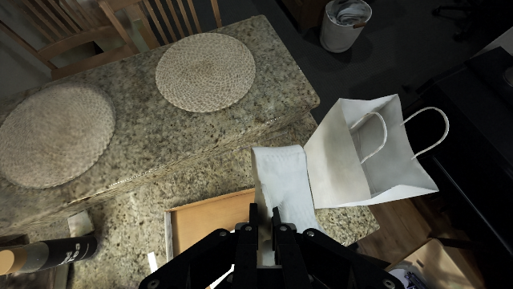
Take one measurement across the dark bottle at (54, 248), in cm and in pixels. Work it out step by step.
Real size ≈ 7.4 cm
Endpoints: (52, 239), (58, 265)
Apparent size = √((58 − 52)² + (265 − 239)²) = 27 px
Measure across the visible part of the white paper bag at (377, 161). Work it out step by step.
Real size ≈ 25.0 cm
Endpoints: (373, 99), (381, 202)
Apparent size = √((381 − 373)² + (202 − 99)²) = 103 px
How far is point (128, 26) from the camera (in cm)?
130.7
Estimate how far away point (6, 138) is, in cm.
64.8
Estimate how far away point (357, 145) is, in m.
0.640
